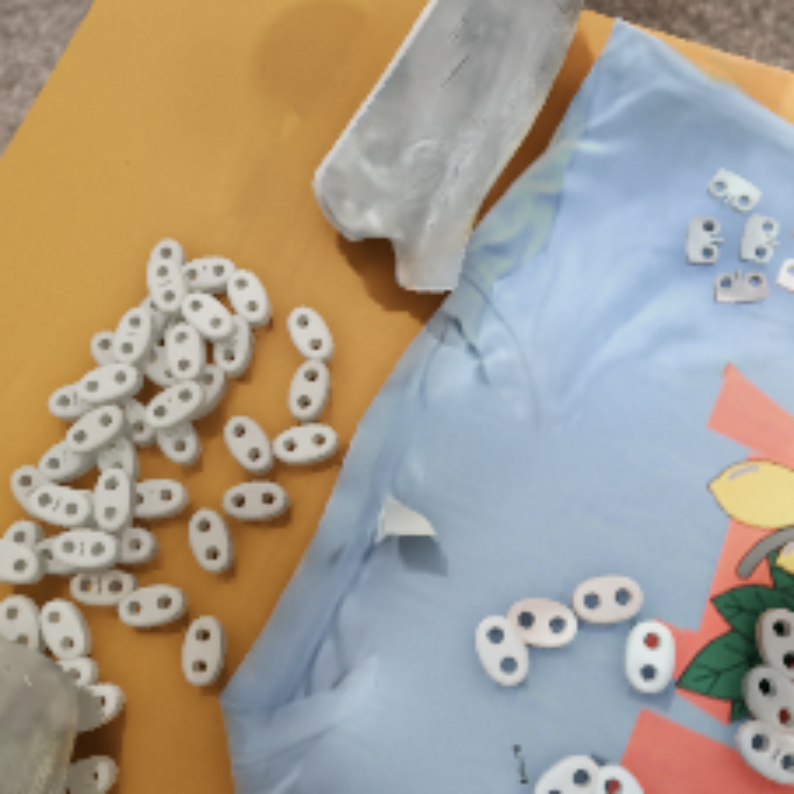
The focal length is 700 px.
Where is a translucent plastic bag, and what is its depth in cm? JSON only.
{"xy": [397, 159], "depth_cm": 22.8}
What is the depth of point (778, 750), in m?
0.216
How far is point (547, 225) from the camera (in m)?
0.254
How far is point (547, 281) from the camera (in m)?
0.253
